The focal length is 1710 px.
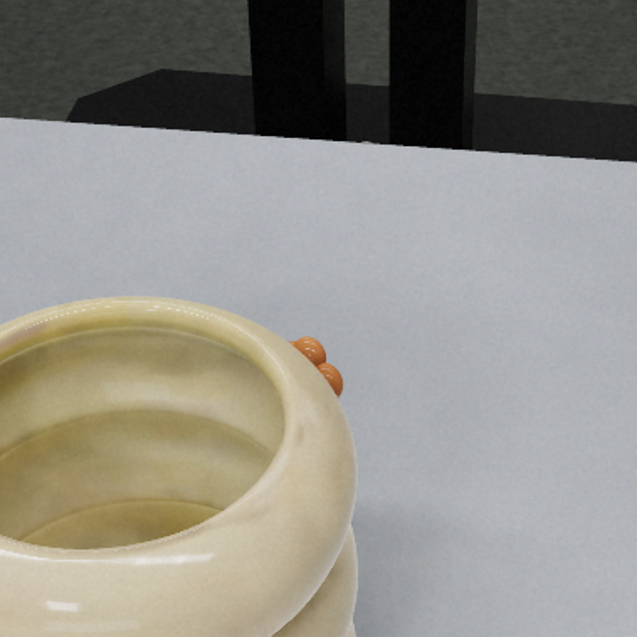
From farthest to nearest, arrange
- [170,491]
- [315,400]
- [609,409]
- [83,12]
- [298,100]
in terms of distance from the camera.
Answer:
[83,12] > [298,100] > [609,409] > [170,491] > [315,400]

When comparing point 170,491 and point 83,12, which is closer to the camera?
point 170,491

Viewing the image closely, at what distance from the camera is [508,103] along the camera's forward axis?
151.7 cm

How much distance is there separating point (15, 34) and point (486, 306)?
1.693 meters

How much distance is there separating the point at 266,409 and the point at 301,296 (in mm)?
156

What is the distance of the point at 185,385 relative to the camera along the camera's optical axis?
0.407 meters

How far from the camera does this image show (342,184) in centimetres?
60.0

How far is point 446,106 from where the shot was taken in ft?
3.770

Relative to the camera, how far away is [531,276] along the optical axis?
21.88 inches

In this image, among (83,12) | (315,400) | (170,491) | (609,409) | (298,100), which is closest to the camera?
(315,400)

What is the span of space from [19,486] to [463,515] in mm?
126

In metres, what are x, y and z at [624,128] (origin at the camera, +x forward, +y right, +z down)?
(1.481, 0.266, -0.165)

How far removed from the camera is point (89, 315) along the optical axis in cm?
38.7

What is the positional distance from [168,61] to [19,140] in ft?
4.852

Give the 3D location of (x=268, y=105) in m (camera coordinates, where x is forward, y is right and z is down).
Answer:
(1.174, -0.034, -0.146)

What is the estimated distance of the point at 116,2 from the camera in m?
2.203

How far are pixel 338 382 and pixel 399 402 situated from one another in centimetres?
12.5

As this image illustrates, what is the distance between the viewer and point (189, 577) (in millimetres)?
328

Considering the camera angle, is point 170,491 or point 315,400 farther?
point 170,491

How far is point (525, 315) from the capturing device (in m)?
0.540

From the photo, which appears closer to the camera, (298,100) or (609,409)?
(609,409)

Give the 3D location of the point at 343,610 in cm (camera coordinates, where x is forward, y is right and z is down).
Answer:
(37.4, 0.6, 6.4)

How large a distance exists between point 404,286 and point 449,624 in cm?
14.4
